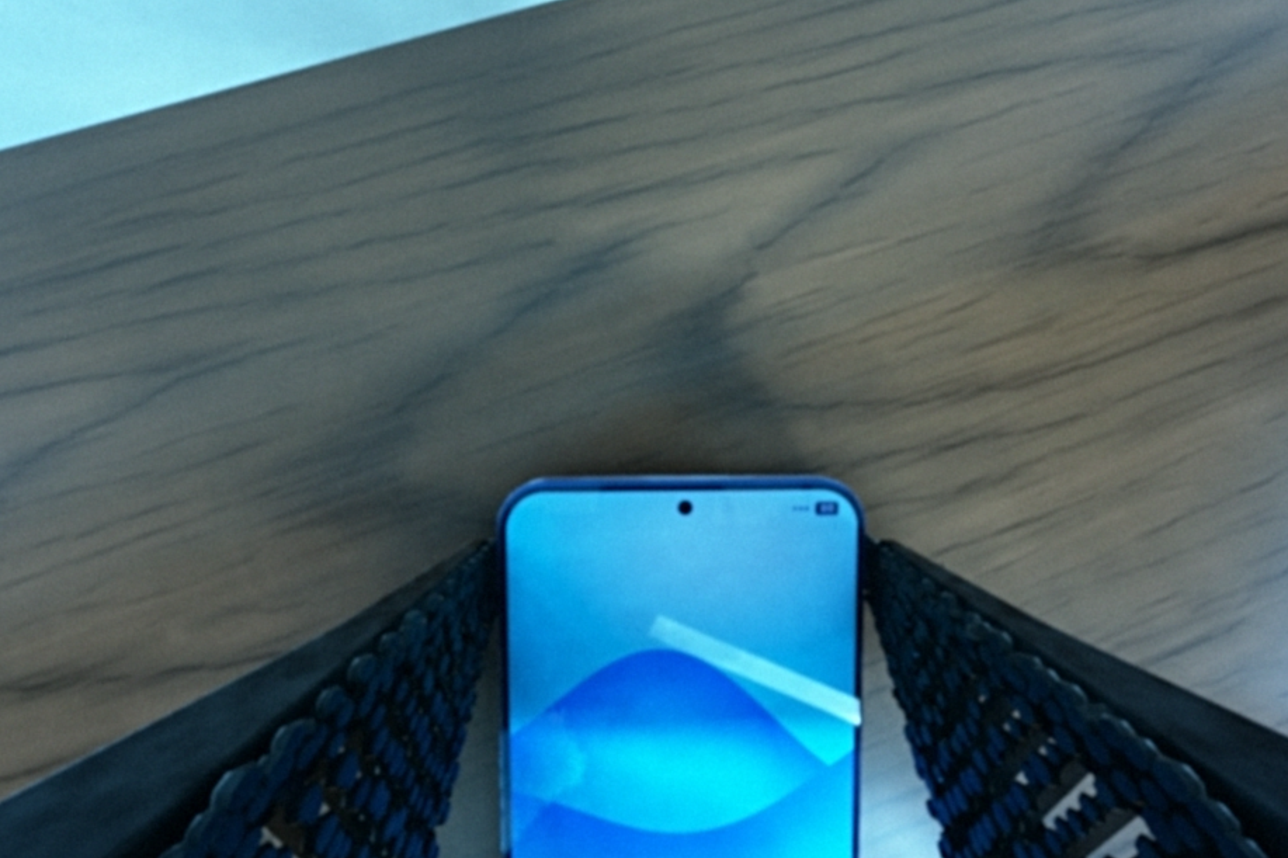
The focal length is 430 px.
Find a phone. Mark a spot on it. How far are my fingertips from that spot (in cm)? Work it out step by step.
Where the fingertips would meet: pixel (684, 564), depth ≈ 9.3 cm
Phone: pixel (740, 750), depth ≈ 9.1 cm
Ahead = object depth - fingertip depth = 9.1 - 9.3 = -0.2 cm
Right of the fingertips ≈ 1.2 cm
Down from the fingertips ≈ 3.9 cm
Straight-line distance = √(ahead² + right² + down²) = √((-0.2)² + 1.2² + 3.9²) = 4.1 cm
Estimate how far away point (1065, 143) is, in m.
0.126
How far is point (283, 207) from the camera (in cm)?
11.3
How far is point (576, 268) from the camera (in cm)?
11.6
